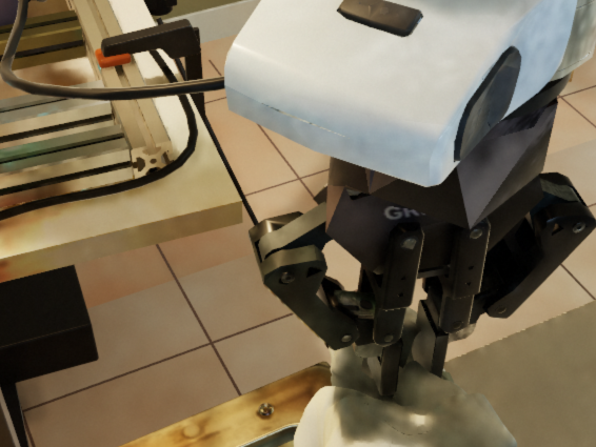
- Find the depth of point x=303, y=231. (in centimetres) Leave out the unit.
= 35.1
- Along the viewing direction, how far away is point x=534, y=81? (in centimetres) Leave out the unit.
= 26.7
- Please tell me the depth of point x=395, y=97 as seen from the camera. (in centimetres) Leave out the unit.
= 23.5
